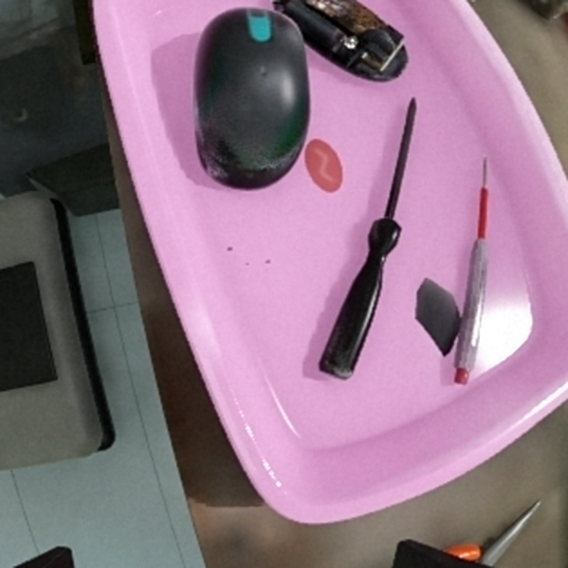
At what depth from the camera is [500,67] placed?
0.23 meters

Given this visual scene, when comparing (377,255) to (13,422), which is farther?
(13,422)

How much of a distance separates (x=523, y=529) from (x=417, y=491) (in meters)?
0.12

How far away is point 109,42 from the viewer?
176 millimetres

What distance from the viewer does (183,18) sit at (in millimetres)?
224

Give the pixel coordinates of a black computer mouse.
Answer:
(231, 58)

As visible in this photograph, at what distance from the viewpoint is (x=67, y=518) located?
766mm

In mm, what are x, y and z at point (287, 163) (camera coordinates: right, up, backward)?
(2, 56, -204)

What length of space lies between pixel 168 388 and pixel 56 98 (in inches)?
21.50

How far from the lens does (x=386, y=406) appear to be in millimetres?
214

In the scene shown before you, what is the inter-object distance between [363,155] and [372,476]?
15.9 centimetres

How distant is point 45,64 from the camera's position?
467 millimetres

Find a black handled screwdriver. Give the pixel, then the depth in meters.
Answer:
(352,334), 0.200 meters

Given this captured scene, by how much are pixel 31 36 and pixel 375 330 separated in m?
0.50

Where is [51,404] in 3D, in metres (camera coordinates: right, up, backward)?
(-0.359, -0.196, -0.620)

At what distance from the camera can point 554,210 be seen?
0.23m

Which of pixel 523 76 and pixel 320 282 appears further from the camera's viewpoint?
pixel 523 76

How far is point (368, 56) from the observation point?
229 millimetres
